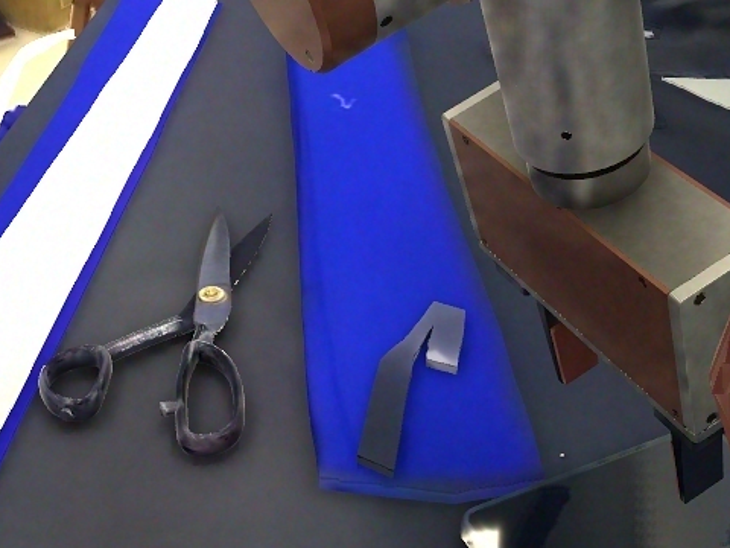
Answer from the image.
The black scissors at [204, 318] and the long blue strip at [114, 32] are 47.0 cm apart.
The estimated depth of the black scissors at [204, 318] from the camera is 67.4 cm.
The distance from the camera to the long blue strip at [114, 32] is 104.3 cm.
